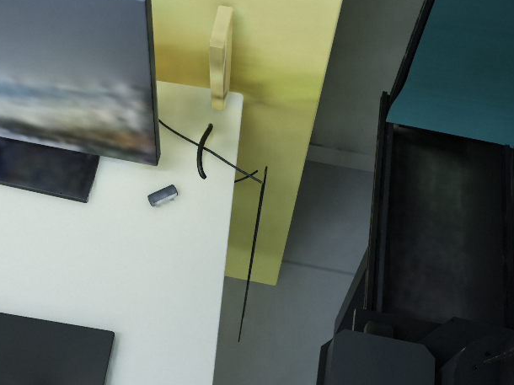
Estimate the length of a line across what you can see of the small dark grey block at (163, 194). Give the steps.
True size ~ 4.1 cm
Edge pixels: (149, 201), (175, 189)
Apparent size = sqrt((175 - 149)**2 + (201 - 189)**2) = 29 px
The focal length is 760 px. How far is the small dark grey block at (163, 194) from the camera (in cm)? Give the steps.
Distance = focal length * true size / apparent size = 760 * 4.1 / 29 = 107.4 cm
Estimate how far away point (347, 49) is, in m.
1.601
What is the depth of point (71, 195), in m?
1.060
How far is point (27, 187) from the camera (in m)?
1.066
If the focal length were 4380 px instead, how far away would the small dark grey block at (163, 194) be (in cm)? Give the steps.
Distance = focal length * true size / apparent size = 4380 * 4.1 / 29 = 619.2 cm
